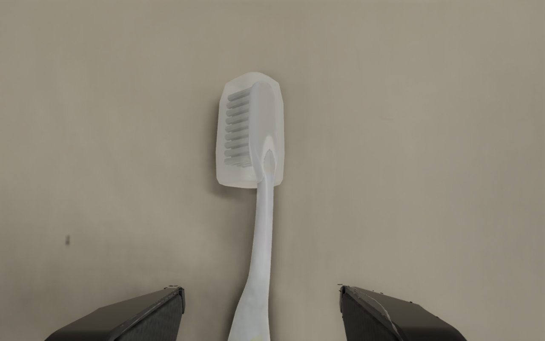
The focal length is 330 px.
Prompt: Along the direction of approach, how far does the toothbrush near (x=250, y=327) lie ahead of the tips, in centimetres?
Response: 1.5cm

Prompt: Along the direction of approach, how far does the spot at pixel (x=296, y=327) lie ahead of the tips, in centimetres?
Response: 2.8cm

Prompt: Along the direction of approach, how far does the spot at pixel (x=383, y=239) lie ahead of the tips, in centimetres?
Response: 4.0cm

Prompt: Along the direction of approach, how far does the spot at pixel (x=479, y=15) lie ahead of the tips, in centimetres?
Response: 7.5cm

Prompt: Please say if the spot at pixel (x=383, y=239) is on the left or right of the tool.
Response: right

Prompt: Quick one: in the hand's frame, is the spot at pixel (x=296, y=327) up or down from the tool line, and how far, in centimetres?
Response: 3.4cm down

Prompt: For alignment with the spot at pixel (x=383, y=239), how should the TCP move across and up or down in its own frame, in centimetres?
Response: 3.7cm to the right / 1.1cm down

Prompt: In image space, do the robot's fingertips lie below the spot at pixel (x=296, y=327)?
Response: no

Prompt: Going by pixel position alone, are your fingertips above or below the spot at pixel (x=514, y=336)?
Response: above

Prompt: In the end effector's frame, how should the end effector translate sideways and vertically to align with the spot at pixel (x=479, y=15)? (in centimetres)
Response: 7.9cm to the right / 6.5cm up

